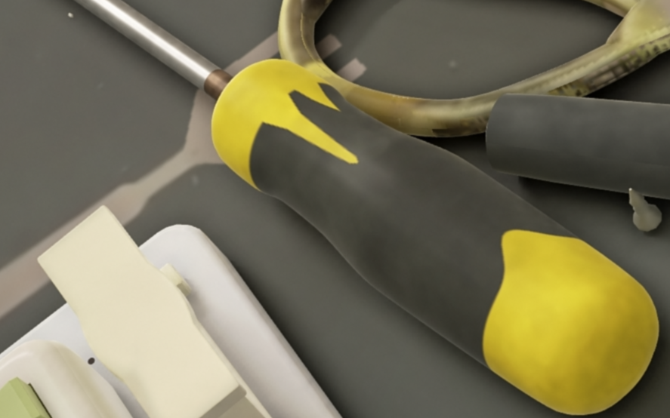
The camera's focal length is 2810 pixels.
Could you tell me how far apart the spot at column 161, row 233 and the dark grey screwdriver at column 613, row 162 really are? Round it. Approximately 5 inches
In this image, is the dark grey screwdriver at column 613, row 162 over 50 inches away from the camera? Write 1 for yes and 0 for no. 0
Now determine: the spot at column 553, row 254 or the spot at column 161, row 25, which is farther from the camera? The spot at column 161, row 25
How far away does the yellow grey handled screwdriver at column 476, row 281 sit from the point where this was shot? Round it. Approximately 25 inches
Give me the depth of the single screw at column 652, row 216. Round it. Approximately 26 inches
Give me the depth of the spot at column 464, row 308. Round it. Approximately 25 inches
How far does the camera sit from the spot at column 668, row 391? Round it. Approximately 25 inches
